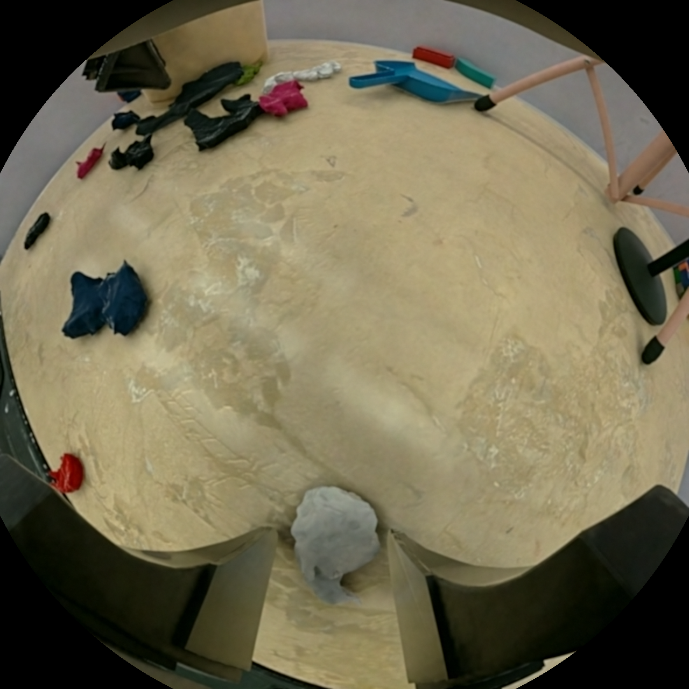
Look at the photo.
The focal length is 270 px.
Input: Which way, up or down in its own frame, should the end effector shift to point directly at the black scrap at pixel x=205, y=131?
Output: up
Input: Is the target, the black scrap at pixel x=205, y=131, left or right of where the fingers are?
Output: left
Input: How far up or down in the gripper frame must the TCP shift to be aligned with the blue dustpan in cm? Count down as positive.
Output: -31.2
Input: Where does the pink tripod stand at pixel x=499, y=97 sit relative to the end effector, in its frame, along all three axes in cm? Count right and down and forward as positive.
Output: (17.0, -31.7, 14.2)
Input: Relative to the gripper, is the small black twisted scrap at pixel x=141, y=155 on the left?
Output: Yes
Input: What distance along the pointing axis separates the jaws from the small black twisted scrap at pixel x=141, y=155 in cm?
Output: 12.4
